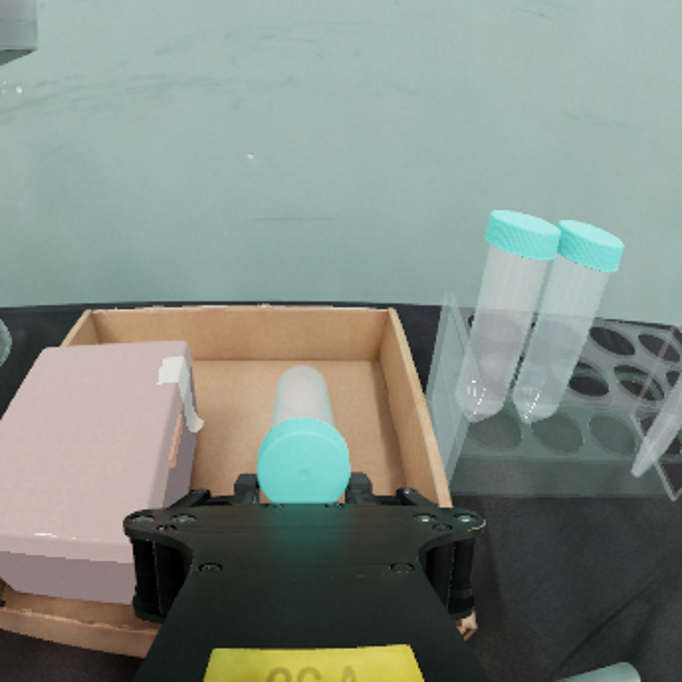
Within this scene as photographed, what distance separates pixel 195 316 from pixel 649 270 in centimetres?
72.6

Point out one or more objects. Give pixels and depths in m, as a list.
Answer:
- large test tube [573,300]: 0.202 m
- clear test tube rack [546,458]: 0.197 m
- pink pipette tip box [74,409]: 0.173 m

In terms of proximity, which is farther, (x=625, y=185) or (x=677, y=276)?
(x=677, y=276)

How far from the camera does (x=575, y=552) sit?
7.53 inches

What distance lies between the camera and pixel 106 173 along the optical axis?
555 millimetres

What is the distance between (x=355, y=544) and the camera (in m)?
0.091

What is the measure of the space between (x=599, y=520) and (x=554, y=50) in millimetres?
557

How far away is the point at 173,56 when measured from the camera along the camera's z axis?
475 millimetres

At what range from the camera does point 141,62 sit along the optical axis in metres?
0.474

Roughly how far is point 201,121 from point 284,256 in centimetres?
22.0

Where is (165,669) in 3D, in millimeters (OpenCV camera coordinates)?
(-21, 40, 43)

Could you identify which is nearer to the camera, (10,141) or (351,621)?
(351,621)

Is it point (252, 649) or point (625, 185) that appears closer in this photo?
point (252, 649)

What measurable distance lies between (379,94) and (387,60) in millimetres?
45

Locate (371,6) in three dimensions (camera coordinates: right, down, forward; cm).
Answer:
(4.5, -39.7, 45.6)

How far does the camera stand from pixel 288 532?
98 millimetres

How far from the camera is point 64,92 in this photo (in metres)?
0.480

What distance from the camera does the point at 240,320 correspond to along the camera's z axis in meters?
0.286
